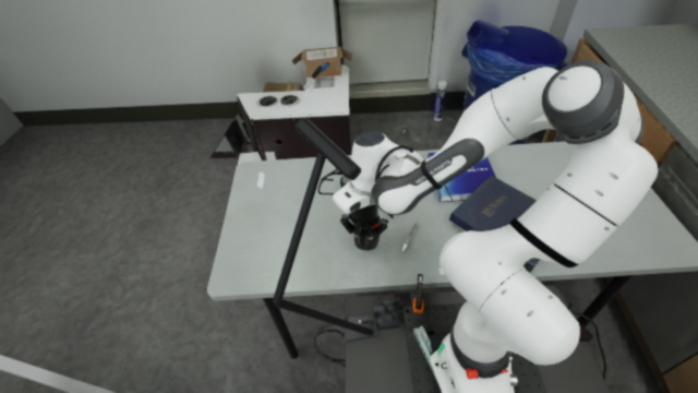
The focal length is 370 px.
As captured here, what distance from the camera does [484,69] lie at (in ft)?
7.08

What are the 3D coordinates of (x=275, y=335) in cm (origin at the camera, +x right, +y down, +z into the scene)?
(-35.1, 66.3, 177.5)

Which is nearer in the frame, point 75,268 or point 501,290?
point 501,290

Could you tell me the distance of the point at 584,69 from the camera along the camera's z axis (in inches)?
20.90

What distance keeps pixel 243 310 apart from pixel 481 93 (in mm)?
1864

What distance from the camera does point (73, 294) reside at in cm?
200.3

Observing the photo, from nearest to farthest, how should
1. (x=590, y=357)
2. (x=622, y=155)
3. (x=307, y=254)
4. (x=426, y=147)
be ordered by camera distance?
(x=622, y=155)
(x=590, y=357)
(x=307, y=254)
(x=426, y=147)

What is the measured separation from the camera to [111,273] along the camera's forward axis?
207.8 centimetres

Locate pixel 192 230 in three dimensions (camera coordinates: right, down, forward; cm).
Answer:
(-94.6, 20.8, 225.2)

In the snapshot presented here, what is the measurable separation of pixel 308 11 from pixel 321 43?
0.22 meters

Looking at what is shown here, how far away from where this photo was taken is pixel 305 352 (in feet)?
5.62

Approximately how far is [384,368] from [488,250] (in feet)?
1.56

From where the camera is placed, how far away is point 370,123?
113.17 inches

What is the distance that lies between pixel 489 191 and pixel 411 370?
0.66 meters

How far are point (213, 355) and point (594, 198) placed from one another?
1.71 m

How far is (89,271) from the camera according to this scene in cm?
209.8

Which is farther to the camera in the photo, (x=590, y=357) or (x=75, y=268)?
(x=75, y=268)

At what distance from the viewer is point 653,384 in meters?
1.53

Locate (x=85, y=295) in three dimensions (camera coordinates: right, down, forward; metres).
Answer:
(-1.409, 0.528, 1.993)

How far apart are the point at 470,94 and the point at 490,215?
4.777ft

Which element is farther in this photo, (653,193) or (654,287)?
(654,287)

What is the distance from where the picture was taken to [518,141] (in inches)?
96.86

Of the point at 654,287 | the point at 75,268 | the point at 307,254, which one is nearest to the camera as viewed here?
the point at 307,254
